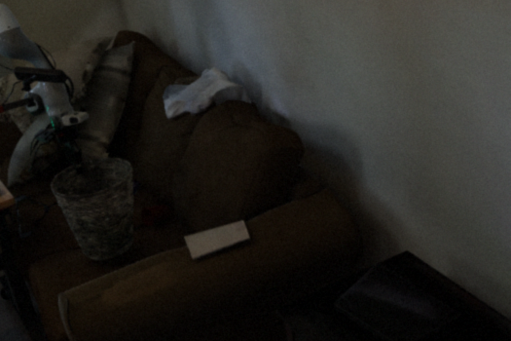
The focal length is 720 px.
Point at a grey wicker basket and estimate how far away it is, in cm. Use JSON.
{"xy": [99, 251], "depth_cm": 246.2}
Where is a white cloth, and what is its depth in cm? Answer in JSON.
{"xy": [177, 102], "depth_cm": 279.2}
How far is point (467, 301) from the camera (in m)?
1.728
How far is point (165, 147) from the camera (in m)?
2.841
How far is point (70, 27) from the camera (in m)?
4.070
